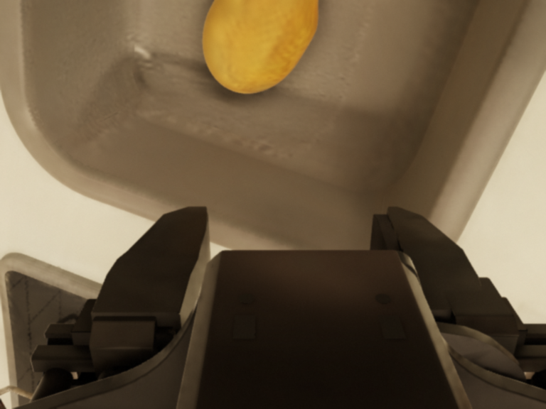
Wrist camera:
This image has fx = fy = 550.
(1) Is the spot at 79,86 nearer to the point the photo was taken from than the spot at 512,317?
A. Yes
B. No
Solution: B
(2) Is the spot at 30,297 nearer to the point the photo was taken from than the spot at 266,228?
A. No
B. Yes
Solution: A
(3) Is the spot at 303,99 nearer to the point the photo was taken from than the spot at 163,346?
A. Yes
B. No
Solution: B
